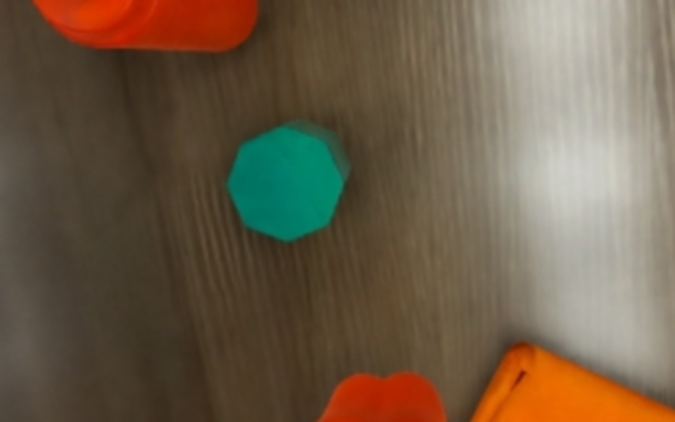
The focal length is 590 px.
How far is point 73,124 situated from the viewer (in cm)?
24.4

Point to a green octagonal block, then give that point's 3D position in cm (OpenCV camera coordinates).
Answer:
(284, 194), at (-1.7, -0.6, 20.2)

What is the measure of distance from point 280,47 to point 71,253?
12.2 cm

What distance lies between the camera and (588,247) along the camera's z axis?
0.239 metres

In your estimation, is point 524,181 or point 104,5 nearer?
point 104,5

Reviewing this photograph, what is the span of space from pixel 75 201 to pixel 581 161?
0.677 ft

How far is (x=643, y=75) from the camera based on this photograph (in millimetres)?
223

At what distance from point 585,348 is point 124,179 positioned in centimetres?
20.5

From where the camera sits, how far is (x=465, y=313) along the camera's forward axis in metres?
0.249

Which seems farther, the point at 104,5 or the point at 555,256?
the point at 555,256

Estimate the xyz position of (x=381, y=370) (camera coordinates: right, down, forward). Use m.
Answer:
(0.019, 0.068, 0.257)

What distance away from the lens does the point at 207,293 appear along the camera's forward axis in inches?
10.06

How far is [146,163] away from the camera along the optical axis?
0.806 feet

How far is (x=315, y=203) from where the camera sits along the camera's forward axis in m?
0.202

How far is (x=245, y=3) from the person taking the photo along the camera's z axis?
21.0 centimetres

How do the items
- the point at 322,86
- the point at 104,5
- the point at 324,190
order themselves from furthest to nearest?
the point at 322,86, the point at 324,190, the point at 104,5

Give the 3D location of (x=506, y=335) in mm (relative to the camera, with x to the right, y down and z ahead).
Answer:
(72, 52, 250)

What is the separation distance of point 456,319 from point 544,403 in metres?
0.047
